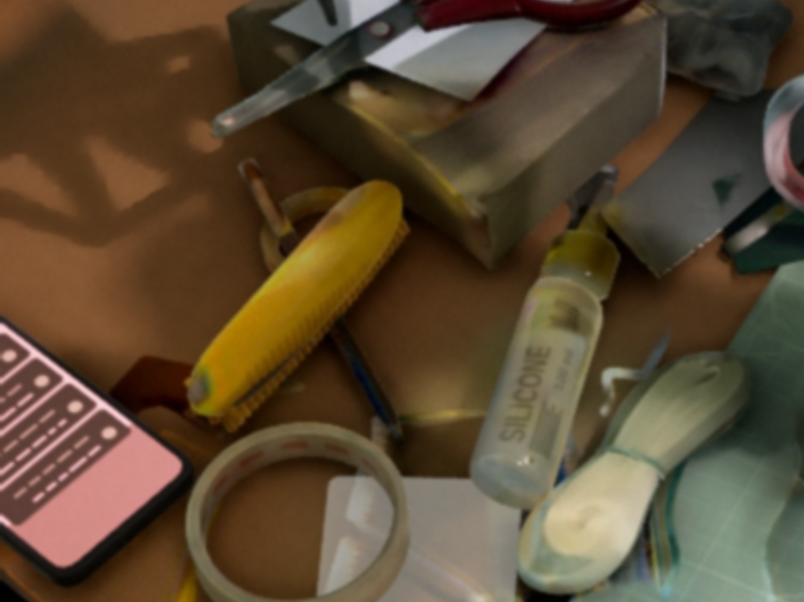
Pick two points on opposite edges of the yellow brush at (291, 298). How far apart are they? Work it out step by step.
Physical size: about 3.2 cm
Endpoints: (270, 279), (328, 331)
Size in pixels = sqrt((328 - 270)^2 + (331 - 279)^2) = 78 px
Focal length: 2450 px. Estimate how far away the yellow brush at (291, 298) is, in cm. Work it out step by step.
Depth = focal length * physical size / size in pixels = 2450 * 3.2 / 78 = 100.5 cm
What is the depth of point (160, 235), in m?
1.02
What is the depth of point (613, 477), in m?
0.91
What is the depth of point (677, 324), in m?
0.98
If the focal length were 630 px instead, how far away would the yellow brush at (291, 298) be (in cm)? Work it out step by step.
Depth = focal length * physical size / size in pixels = 630 * 3.2 / 78 = 25.8 cm
